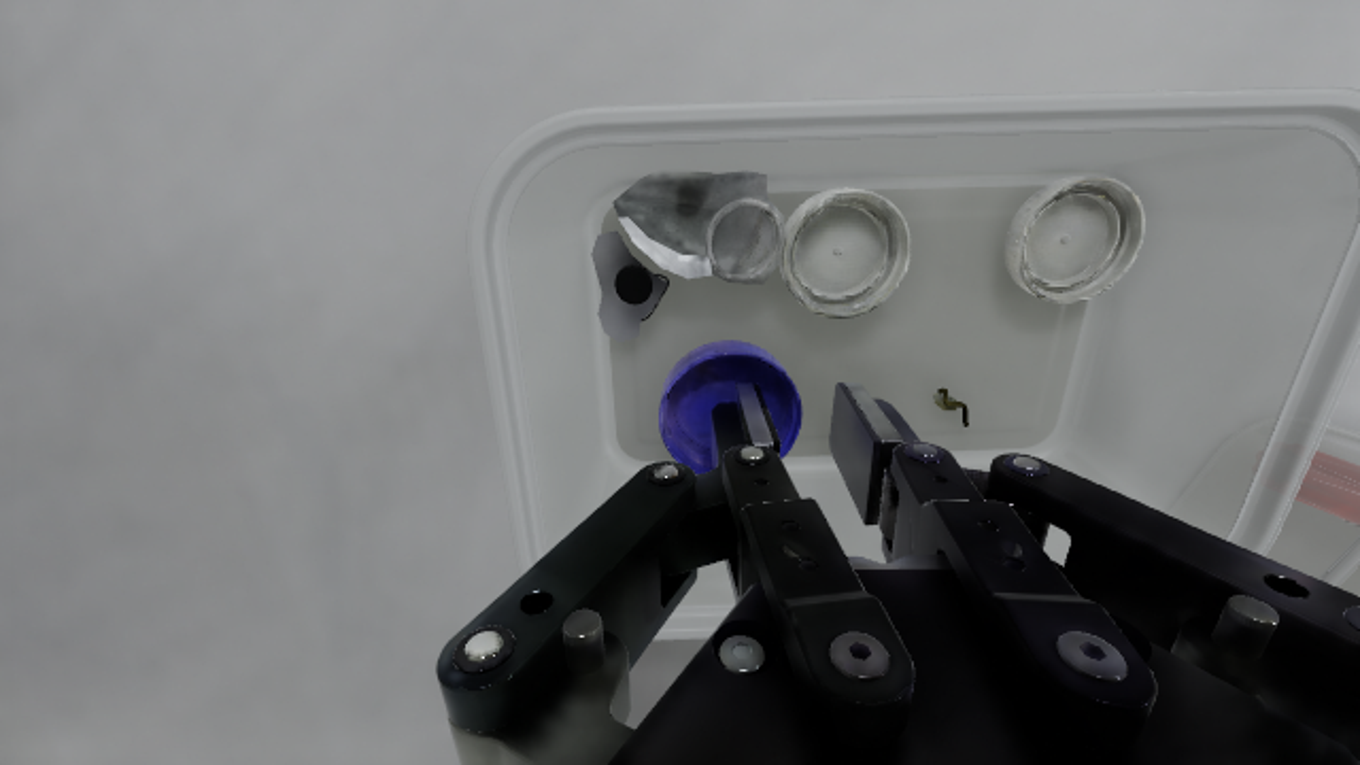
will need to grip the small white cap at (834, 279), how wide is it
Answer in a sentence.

Side to side, the width of the small white cap at (834, 279) is about 3.3 centimetres.

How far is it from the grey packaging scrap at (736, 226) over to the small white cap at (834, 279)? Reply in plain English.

Straight-line distance, the grey packaging scrap at (736, 226) to the small white cap at (834, 279): 3.4 centimetres.

